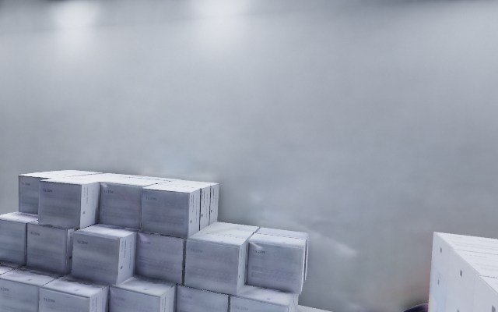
open gripper how much for the stack box at column 57, row 209? Round it. 11 cm
Estimate the distance from the camera to the stack box at column 57, row 209. Round it. 58 cm
If I drew a straight line from the box at column 439, row 240 to the stack box at column 57, row 209, how long would it be? Round it. 64 cm
